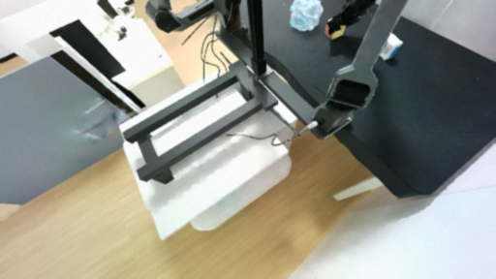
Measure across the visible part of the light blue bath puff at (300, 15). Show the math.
True span ≈ 12.5 cm
Endpoints: (290, 15), (320, 15)
Span in pixels = 320 − 290 = 30 px
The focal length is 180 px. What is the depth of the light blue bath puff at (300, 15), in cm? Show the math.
Depth = focal length × true span ÷ span in pixels = 180 × 12.5 ÷ 30 = 75.0 cm
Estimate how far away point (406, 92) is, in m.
0.64
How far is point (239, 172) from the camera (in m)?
0.69
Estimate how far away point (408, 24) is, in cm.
77.5
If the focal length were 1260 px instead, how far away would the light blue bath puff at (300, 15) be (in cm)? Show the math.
Depth = focal length × true span ÷ span in pixels = 1260 × 12.5 ÷ 30 = 525.0 cm
